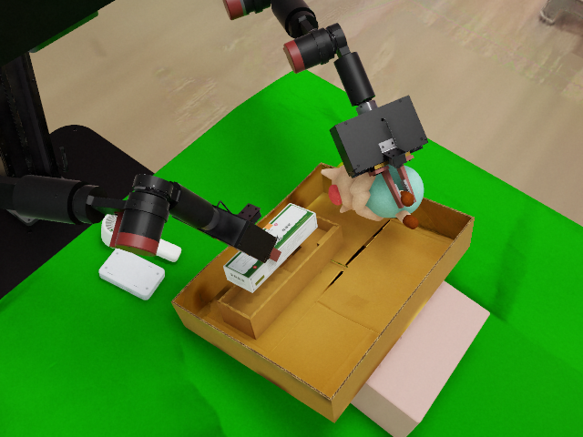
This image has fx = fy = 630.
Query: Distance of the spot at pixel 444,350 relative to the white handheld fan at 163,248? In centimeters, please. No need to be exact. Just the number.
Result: 54
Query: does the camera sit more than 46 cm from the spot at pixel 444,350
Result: Yes.
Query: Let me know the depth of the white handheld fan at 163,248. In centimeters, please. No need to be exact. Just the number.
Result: 120
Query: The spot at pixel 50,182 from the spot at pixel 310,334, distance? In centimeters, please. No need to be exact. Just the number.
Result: 49
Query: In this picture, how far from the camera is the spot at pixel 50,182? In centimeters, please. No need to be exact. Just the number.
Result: 85
